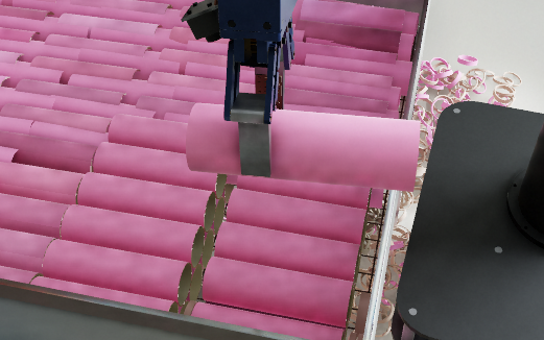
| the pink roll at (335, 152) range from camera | 0.531 m. |
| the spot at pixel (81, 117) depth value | 1.088 m. |
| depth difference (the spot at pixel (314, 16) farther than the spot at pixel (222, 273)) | 0.370 m. |
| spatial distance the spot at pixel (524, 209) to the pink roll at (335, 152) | 0.804 m. |
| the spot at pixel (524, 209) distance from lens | 1.236 m. |
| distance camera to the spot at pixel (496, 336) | 1.121 m. |
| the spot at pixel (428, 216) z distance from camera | 1.269 m. |
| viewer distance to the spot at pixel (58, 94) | 1.121 m. |
